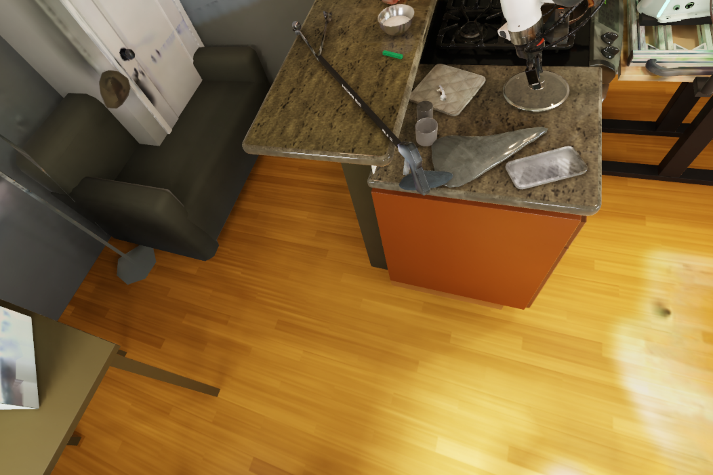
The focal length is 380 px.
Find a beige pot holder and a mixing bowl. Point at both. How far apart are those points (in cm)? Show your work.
Beige pot holder: at (467, 86), depth ≈ 134.2 cm
Mixing bowl: at (394, 24), depth ≈ 130.7 cm
Gap in the image plane ≈ 33.3 cm
Depth gap = 134.2 - 130.7 = 3.5 cm
Total distance = √(gap in the image plane² + depth gap²) = √(33.3² + 3.5²) = 33.5 cm
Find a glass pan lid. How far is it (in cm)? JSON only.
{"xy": [558, 91], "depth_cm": 121.9}
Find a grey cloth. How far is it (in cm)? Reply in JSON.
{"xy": [474, 152], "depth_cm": 117.5}
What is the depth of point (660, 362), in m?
1.558
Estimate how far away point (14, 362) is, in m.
1.213
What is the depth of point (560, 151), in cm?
112.7
